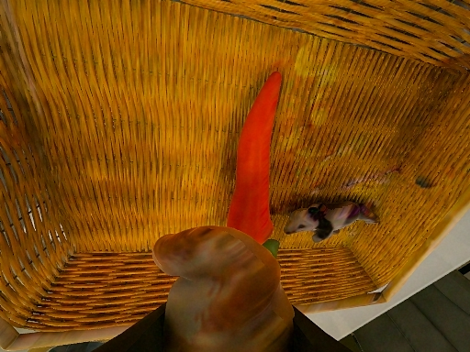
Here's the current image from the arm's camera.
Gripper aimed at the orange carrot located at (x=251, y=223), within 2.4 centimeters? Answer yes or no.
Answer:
No.
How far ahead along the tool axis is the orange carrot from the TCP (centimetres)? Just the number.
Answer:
5.0
